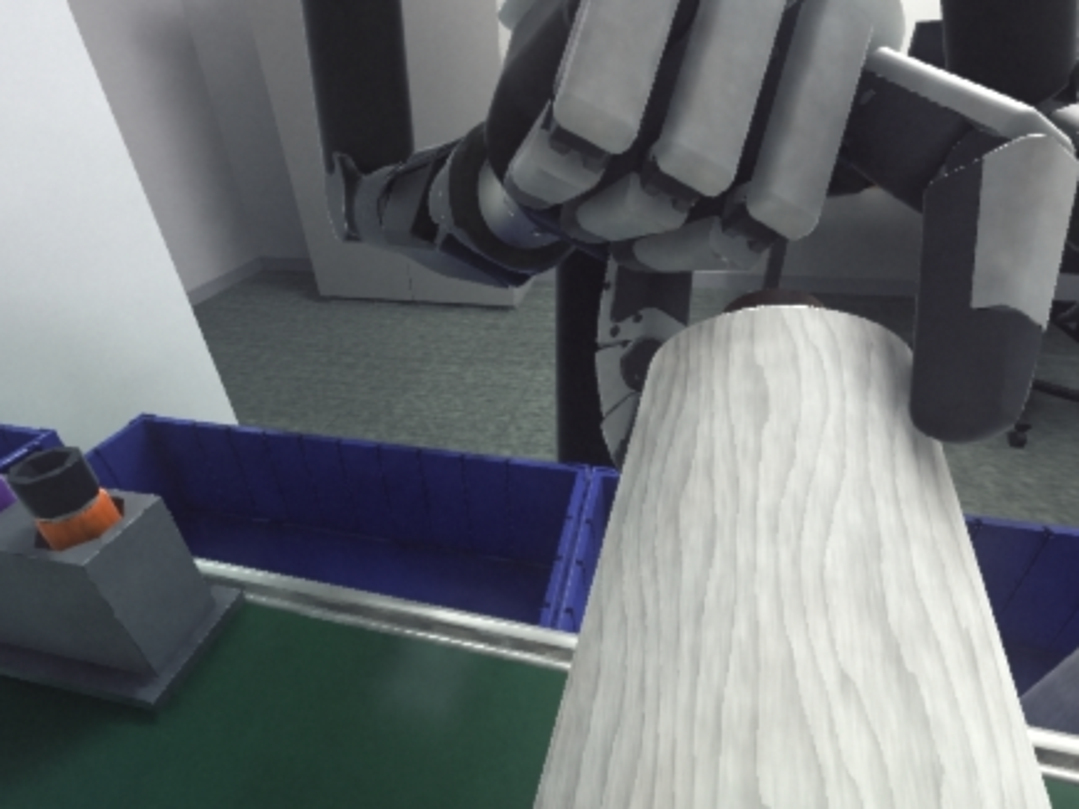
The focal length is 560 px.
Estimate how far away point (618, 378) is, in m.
0.17
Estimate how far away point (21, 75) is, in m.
0.69
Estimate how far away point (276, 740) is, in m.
0.24
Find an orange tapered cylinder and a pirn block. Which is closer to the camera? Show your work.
Orange tapered cylinder: pixel (70, 490), depth ≈ 22.5 cm
Pirn block: pixel (140, 596), depth ≈ 24.9 cm
Compare the depths: 22.5 < 24.9
Closer: orange tapered cylinder
